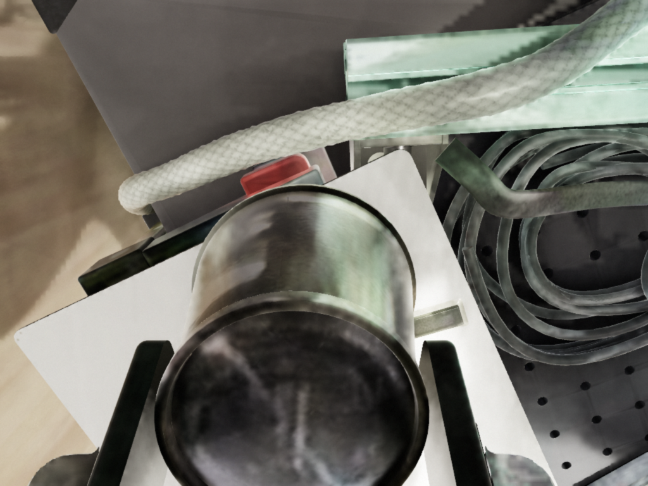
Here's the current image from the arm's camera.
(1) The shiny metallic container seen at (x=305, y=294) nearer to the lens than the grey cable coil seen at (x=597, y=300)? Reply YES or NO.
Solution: YES
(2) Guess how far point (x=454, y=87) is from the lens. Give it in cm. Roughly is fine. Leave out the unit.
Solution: 18
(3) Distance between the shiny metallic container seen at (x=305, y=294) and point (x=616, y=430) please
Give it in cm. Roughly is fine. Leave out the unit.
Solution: 29
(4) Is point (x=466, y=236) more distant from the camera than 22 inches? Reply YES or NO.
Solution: NO
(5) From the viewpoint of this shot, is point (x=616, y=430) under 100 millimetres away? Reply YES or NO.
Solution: NO
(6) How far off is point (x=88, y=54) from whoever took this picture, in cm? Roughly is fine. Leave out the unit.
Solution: 24
